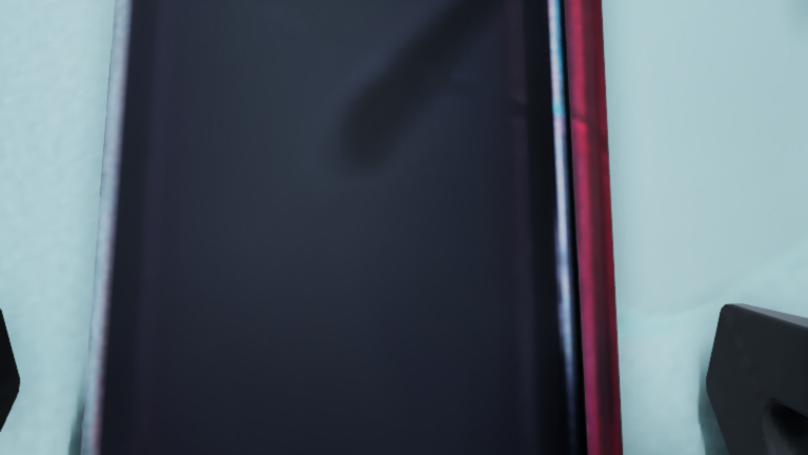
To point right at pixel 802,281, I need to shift 7.1 cm right and 0.1 cm up.
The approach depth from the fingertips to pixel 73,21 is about 5.2 cm.
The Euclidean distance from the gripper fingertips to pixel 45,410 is 5.9 cm.
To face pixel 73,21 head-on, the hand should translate 5.7 cm left and 3.8 cm up.
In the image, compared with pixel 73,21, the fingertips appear lower.
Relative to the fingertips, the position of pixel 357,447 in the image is lower.
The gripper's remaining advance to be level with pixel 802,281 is 1.7 cm.
